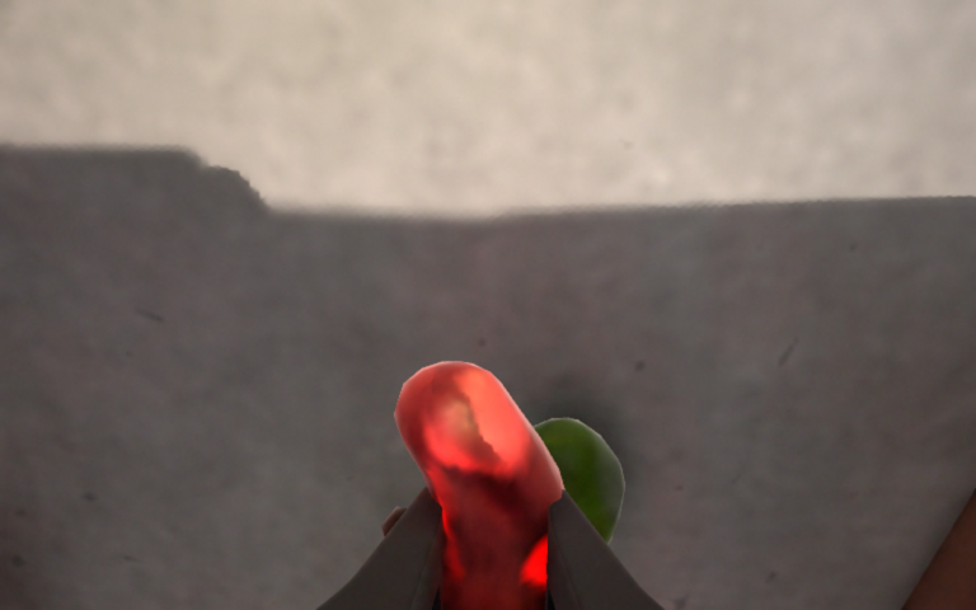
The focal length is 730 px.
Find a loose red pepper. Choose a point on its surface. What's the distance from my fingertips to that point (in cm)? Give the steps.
Where the fingertips would meet: pixel (494, 517), depth ≈ 11.4 cm
Loose red pepper: pixel (463, 441), depth ≈ 9.0 cm
Ahead = object depth - fingertip depth = 9.0 - 11.4 = -2.4 cm
Right of the fingertips ≈ -0.4 cm
Down from the fingertips ≈ -1.6 cm
Distance = sqrt(ahead^2 + right^2 + down^2) = sqrt((-2.4)^2 + (-0.4)^2 + (-1.6)^2) = 2.9 cm
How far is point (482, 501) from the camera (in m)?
0.095
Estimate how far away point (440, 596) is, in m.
0.101
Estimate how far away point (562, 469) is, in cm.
17.5
